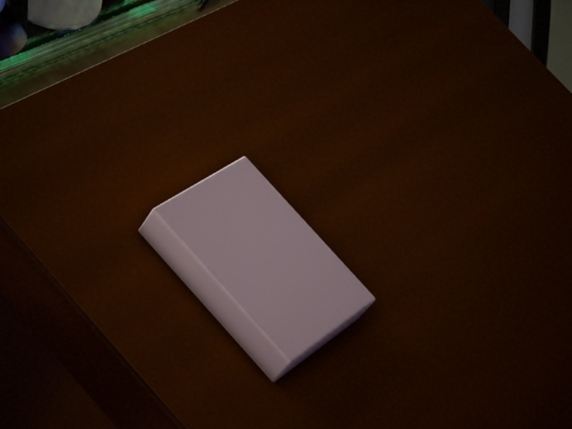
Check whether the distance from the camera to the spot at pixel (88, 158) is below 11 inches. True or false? False
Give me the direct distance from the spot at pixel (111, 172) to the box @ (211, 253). 2.5 inches
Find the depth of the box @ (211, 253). 26.4 inches
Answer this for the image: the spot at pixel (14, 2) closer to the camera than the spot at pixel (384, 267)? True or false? False
